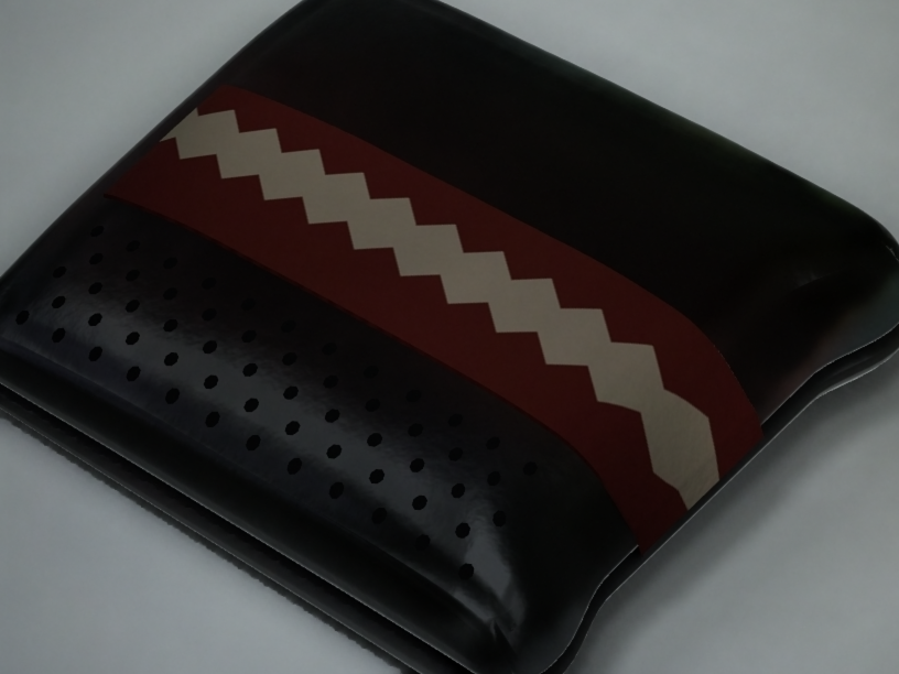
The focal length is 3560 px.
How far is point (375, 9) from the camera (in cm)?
52.6
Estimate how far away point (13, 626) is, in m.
0.48
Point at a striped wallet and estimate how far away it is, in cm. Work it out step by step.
Location: (463, 386)
Endpoints: (280, 584), (600, 76)
Size in pixels = √((600 - 280)² + (584 - 76)²) = 600 px
Actual size ≈ 8.7 cm
Distance = focal length × actual size / size in pixels = 3560 × 8.7 / 600 = 51.6 cm
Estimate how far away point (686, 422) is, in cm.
47.1
